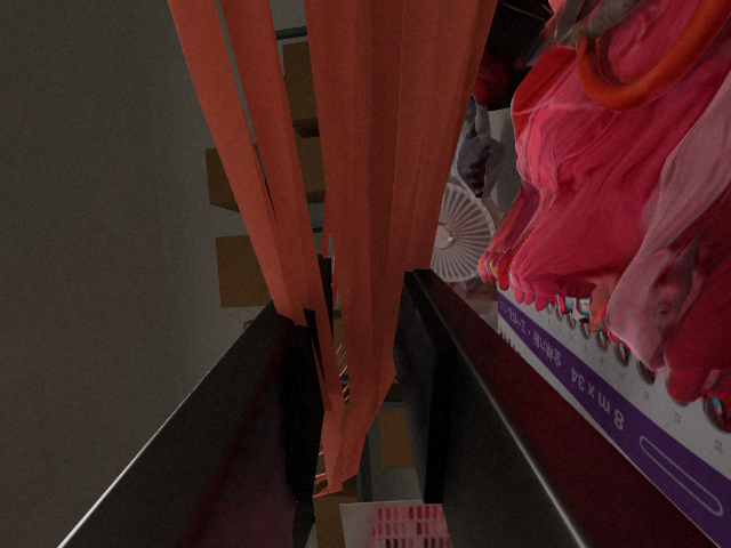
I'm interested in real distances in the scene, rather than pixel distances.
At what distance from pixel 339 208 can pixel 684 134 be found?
154 mm

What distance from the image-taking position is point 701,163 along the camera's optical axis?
0.326 ft

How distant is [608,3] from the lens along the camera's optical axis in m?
0.15

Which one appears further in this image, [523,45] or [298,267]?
[523,45]

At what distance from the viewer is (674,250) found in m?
0.09

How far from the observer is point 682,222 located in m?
0.10

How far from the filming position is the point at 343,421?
87mm

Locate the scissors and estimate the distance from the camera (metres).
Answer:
(687, 56), 0.110 metres

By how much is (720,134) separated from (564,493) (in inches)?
5.08

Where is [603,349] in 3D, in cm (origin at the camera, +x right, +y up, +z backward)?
(10.7, -3.4, -14.2)

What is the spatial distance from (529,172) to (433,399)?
257 millimetres

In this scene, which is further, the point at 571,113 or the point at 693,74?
the point at 571,113

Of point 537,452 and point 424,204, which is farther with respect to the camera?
point 424,204

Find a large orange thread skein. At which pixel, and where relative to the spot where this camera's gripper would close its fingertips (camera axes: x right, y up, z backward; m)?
[403, 144], offset (0.007, 0.029, 0.044)

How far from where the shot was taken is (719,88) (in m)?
0.11

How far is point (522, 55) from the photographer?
291 millimetres

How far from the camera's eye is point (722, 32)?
0.11 m

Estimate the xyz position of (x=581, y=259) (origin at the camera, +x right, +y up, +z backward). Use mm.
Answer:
(98, 6, -143)

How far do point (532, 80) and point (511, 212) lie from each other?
11.7 cm
